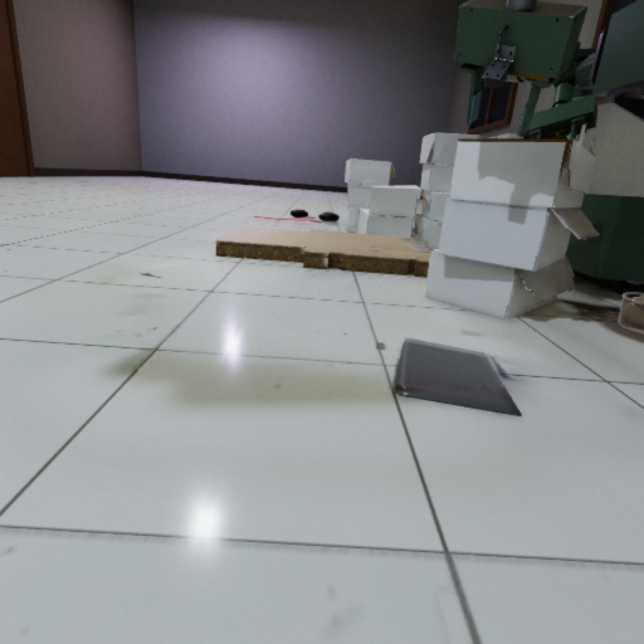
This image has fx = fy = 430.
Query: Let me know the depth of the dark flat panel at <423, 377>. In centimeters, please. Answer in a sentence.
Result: From the lens, the dark flat panel at <423, 377> is about 54.7 cm away.
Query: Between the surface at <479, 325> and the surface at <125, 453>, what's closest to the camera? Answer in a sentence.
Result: When the surface at <479, 325> and the surface at <125, 453> are compared by distance to the camera, the closer is the surface at <125, 453>.
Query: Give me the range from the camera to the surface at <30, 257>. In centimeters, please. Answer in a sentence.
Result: Measured from the camera, the surface at <30, 257> is 102.6 cm away.
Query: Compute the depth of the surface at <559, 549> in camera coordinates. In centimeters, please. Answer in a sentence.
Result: Along the camera's viewing axis, the surface at <559, 549> is 30.4 cm out.
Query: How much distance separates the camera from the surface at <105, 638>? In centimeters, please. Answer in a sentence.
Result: From the look of it, the surface at <105, 638> is 22.4 cm from the camera.
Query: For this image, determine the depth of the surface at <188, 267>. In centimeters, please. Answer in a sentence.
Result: The scene depth at the surface at <188, 267> is 105.4 cm.
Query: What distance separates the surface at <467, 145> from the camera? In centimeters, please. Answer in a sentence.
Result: Seen from the camera, the surface at <467, 145> lies at a depth of 77.8 cm.
